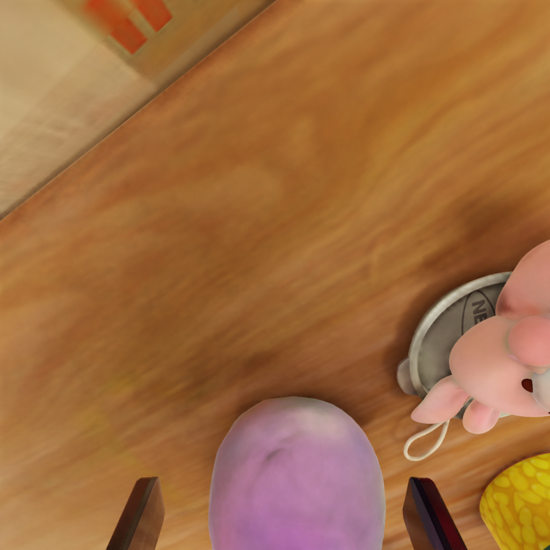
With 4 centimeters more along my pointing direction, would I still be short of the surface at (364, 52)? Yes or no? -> no
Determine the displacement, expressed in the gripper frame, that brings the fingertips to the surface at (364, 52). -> right: 2.3 centimeters, up: 14.1 centimeters, forward: 2.0 centimeters
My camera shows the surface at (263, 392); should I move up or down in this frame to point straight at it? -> up
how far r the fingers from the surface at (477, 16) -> 16.0 centimeters
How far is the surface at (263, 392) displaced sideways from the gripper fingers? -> left: 0.8 centimeters
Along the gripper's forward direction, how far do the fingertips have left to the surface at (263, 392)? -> 1.9 centimeters
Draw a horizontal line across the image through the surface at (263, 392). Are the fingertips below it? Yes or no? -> yes
